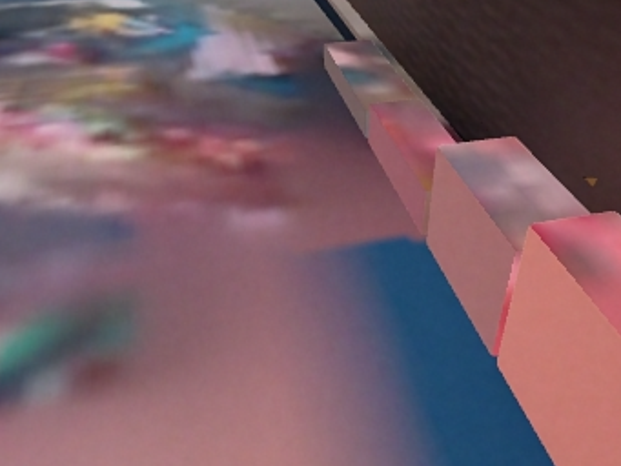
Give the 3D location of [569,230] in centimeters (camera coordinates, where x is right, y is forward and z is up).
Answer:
(15.0, 33.5, 0.2)

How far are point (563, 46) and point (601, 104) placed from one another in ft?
0.21

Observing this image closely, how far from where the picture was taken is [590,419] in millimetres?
303

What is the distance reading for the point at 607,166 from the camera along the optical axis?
0.44m

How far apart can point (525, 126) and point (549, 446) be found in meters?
0.31

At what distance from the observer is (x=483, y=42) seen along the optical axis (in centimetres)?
60.4

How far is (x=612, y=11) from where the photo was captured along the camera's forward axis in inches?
16.05

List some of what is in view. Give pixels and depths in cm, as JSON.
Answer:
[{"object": "box", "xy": [618, 430], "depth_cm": 28.0}]

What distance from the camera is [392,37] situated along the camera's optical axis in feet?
2.86

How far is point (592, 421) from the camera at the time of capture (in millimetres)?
302

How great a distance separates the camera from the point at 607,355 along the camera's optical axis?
0.28 meters

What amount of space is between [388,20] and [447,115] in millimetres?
233

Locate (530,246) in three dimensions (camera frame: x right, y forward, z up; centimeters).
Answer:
(13.0, 34.3, -0.8)

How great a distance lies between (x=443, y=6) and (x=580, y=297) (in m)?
0.47

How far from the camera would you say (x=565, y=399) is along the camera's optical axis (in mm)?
326
